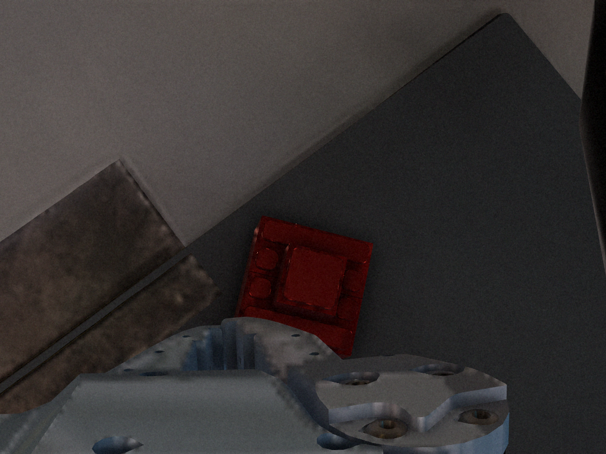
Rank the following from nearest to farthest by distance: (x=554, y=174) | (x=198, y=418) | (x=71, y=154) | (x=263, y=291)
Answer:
(x=198, y=418)
(x=263, y=291)
(x=71, y=154)
(x=554, y=174)

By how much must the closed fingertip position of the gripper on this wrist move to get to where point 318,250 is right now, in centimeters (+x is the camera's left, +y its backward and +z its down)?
(-0.5, -4.7, -1.7)

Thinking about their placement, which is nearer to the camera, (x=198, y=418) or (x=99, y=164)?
(x=198, y=418)

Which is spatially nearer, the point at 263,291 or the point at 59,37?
the point at 263,291

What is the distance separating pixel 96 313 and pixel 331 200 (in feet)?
0.249

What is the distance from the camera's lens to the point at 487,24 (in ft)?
0.918

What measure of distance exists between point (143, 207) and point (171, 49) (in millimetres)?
51

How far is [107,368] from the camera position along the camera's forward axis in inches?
9.19

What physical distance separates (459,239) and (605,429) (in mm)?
72

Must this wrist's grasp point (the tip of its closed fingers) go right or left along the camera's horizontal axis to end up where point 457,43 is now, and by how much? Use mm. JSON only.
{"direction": "right", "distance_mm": 52}

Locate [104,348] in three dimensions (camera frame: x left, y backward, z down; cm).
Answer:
(5.5, -23.4, 3.4)

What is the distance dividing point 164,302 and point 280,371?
113mm

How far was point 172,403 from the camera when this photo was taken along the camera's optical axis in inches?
3.48

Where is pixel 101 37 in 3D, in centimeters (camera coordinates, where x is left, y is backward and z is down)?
(6.1, -25.8, -5.8)

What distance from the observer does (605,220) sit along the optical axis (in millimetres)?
42

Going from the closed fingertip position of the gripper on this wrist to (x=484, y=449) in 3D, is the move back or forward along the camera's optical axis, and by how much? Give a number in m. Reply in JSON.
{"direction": "back", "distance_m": 0.092}

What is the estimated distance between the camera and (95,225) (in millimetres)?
245

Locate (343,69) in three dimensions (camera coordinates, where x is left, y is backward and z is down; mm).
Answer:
(-13, -269, -50)

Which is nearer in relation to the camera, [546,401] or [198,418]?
[198,418]

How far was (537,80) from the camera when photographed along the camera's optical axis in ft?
0.906

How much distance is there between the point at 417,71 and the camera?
273 mm

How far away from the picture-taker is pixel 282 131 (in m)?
0.261

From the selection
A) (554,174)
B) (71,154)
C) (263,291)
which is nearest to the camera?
(263,291)

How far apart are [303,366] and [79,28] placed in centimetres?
18.5

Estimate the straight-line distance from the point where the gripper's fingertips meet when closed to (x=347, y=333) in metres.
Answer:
0.053

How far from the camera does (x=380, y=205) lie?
0.257 metres
